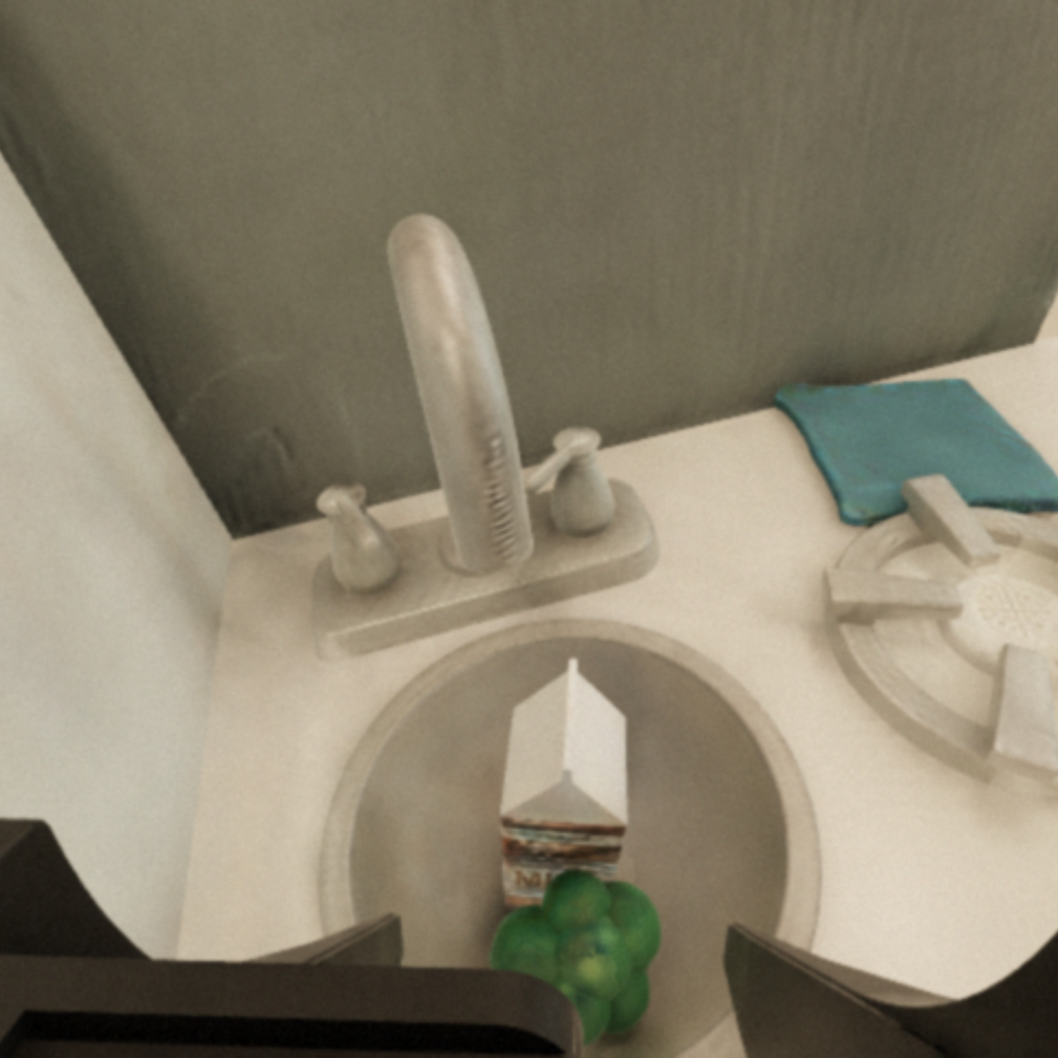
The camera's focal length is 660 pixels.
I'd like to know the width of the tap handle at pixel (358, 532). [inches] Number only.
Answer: 0.9
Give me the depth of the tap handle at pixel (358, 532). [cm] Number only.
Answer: 23.9
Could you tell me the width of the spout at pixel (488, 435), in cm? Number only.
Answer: 1.9
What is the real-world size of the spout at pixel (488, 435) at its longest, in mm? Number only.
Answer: 90
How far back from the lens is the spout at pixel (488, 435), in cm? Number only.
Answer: 15.0
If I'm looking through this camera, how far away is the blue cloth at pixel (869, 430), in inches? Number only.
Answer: 13.3
